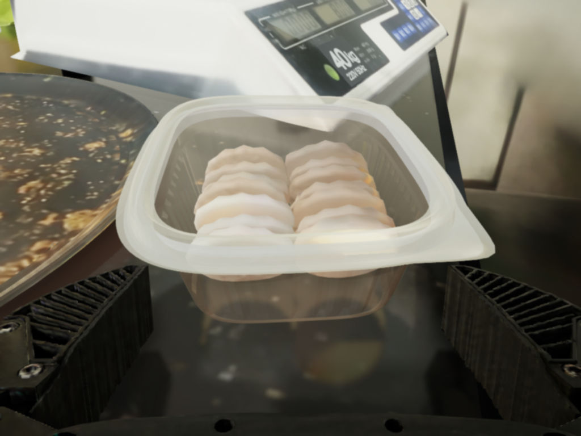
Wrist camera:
What's the camera's distance to the spot at [197, 59]? [centimetres] Leave out the unit. 34.7
Distance of the spot at [16, 358] from the lens? [centimetres] Leave out the unit. 10.7
depth from camera for the spot at [530, 291]
[centimetres] Leave out the unit. 14.1
Estimate how far from the lens the spot at [547, 434] is. [centimetres] Leave out the unit. 6.6
quick q: the spot at [487, 384] farther from cam than the spot at [91, 0]? Answer yes or no. no
From this vantage point, how far off is the spot at [558, 304]? [centimetres] Leave out the unit. 13.5
